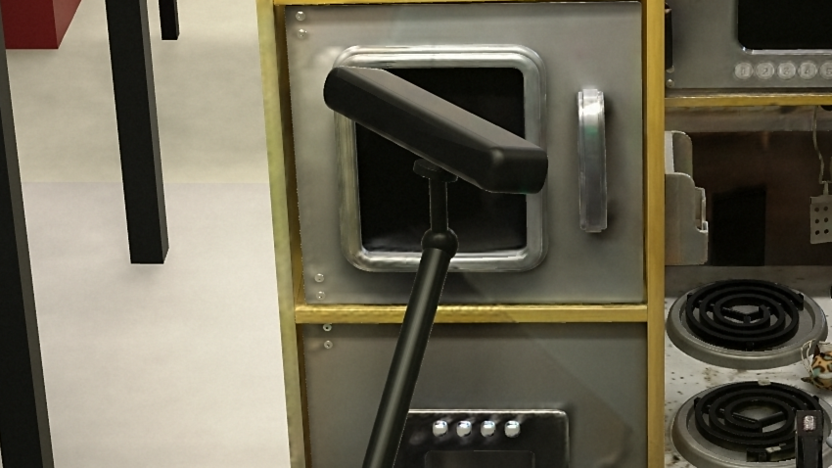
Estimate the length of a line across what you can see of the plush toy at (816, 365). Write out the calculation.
Real size ≈ 3.5 cm
Edges: (816, 344), (816, 387)
Size in pixels = 387 − 344 = 43 px
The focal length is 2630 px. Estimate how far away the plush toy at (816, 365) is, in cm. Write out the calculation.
Depth = focal length × real size ÷ size in pixels = 2630 × 3.5 ÷ 43 = 214.1 cm
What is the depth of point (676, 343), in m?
2.210
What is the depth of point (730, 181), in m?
2.293
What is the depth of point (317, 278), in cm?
192.8
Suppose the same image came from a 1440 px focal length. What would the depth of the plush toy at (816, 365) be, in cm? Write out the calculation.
Depth = focal length × real size ÷ size in pixels = 1440 × 3.5 ÷ 43 = 117.2 cm
